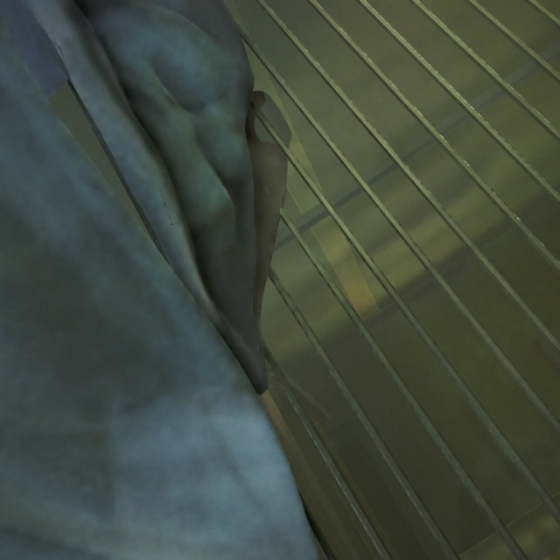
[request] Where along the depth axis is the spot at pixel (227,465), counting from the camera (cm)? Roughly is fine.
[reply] 18
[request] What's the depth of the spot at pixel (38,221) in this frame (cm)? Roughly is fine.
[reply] 17
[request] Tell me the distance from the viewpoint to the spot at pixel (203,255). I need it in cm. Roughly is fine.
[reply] 21
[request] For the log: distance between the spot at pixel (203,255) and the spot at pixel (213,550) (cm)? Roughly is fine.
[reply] 9
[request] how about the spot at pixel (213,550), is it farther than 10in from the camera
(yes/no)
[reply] no
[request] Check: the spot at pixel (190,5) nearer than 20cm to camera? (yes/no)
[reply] no
